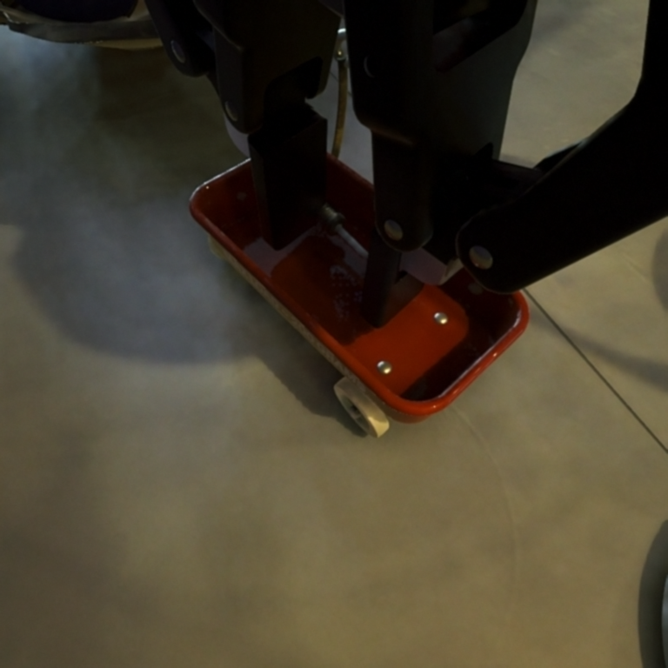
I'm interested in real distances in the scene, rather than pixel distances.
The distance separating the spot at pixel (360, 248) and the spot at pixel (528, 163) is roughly 11 cm.
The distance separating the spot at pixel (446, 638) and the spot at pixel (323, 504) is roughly 5 cm.
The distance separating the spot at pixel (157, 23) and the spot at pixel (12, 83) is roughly 22 cm.
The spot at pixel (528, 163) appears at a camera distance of 20 cm.
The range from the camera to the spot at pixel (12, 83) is 25 cm.
